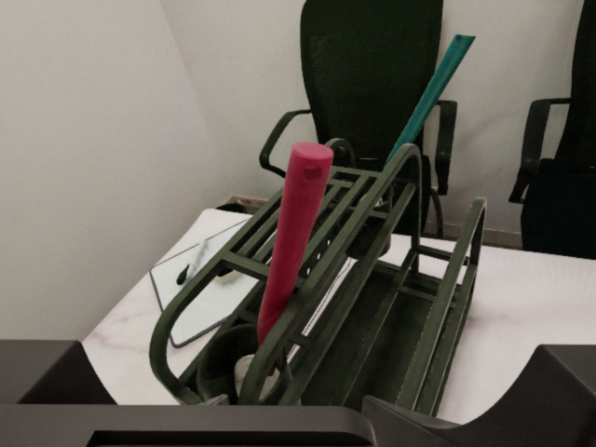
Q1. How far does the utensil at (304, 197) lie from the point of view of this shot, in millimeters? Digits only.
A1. 187

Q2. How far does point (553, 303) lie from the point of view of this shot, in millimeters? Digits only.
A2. 468

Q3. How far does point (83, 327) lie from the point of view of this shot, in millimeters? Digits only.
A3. 1391

